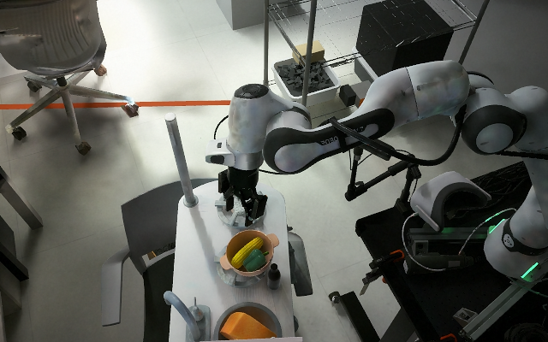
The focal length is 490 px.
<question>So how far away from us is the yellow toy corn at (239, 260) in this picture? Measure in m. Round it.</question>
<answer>1.2 metres</answer>
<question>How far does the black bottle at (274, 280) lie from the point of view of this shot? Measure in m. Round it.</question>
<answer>1.2 metres</answer>
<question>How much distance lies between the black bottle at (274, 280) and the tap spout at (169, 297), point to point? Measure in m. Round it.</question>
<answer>0.3 metres</answer>
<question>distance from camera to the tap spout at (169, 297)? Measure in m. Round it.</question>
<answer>1.1 metres</answer>
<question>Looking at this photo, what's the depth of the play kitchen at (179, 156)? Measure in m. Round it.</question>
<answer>1.2 metres</answer>
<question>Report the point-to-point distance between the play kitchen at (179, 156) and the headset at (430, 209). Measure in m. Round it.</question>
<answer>0.7 metres</answer>
